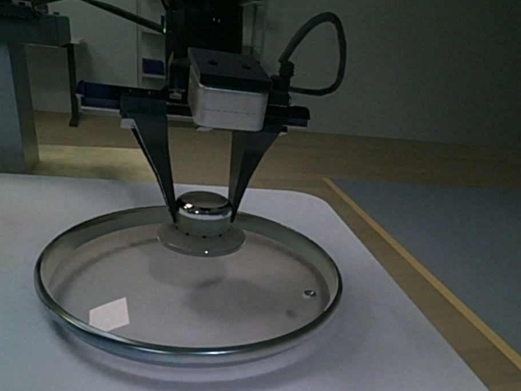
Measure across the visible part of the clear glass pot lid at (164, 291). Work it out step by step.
Actual size ~ 22.0 cm
Opposite edges: (56, 321), (323, 249)
Apparent size = sqrt((323 - 56)**2 + (321 - 249)**2) = 277 px
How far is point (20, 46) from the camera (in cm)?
60.8
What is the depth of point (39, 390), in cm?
25.2
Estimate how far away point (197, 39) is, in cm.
30.1
